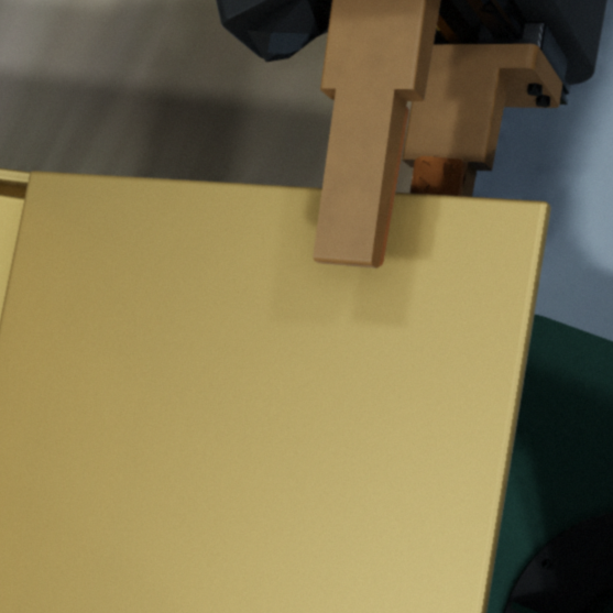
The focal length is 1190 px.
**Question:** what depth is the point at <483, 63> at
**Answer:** Approximately 28.8 centimeters.

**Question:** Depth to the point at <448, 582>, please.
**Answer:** Approximately 24.2 centimeters.

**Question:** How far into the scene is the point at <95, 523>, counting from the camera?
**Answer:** Approximately 28.4 centimeters.

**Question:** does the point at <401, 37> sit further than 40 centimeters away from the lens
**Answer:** Nope.

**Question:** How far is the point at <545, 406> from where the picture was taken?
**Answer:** Approximately 106.6 centimeters.

